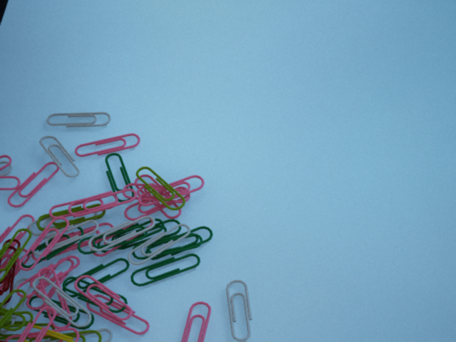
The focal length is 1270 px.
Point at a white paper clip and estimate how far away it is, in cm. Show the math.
Pixel: (93, 114)
Opposite edges: (47, 120), (111, 118)
Span in pixels = √((111 − 47)² + (120 − 118)²) = 64 px
Real span ≈ 2.8 cm
Distance from the camera = focal length × real span / span in pixels = 1270 × 2.8 / 64 = 55.6 cm
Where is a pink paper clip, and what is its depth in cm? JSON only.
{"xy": [7, 229], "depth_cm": 51.6}
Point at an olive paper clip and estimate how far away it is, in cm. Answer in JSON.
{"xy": [138, 170], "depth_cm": 52.3}
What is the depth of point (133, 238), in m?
0.505
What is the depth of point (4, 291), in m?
0.491
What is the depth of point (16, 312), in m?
0.484
